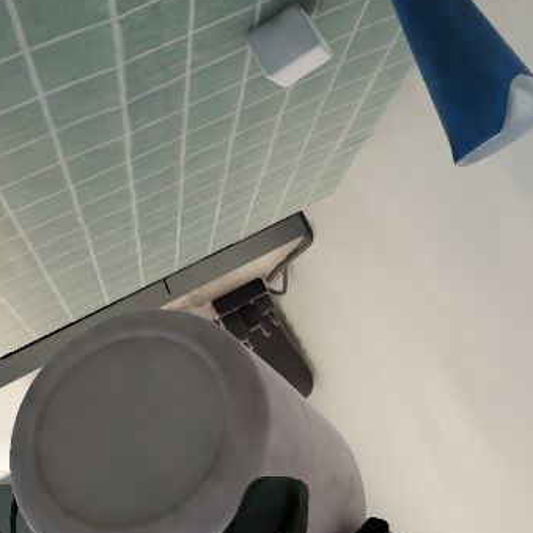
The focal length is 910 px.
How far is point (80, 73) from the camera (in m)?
0.425
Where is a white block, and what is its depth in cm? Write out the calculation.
Pixel: (279, 40)
Endpoints: (259, 65), (317, 28)
Size in the image = sqrt((317 - 259)^2 + (65 - 28)^2) = 69 px
Physical size: about 3.7 cm
Depth = focal length * physical size / size in the image = 910 * 3.7 / 69 = 48.8 cm
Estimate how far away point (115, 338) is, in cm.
19.8
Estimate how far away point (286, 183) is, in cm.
85.7
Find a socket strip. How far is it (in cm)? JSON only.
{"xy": [231, 305], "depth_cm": 128.8}
